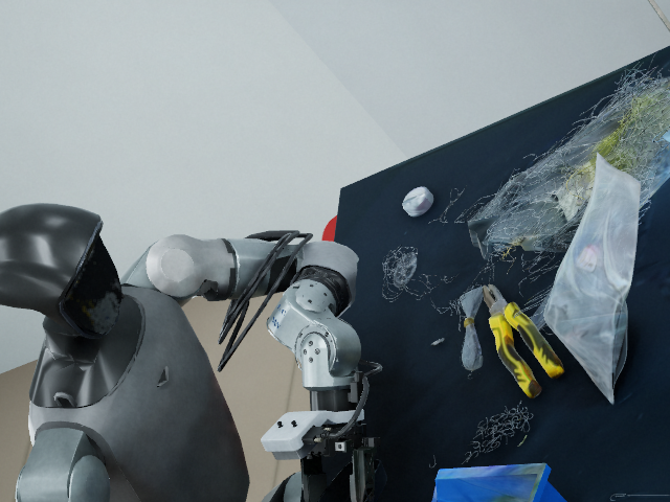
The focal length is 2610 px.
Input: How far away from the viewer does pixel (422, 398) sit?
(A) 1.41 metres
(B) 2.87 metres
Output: (B)
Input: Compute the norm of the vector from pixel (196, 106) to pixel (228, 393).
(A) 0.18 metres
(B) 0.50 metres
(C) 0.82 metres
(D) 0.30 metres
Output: (B)
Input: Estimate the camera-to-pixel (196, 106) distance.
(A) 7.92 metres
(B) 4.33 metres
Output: (B)
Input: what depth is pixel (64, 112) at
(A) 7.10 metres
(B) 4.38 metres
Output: (B)
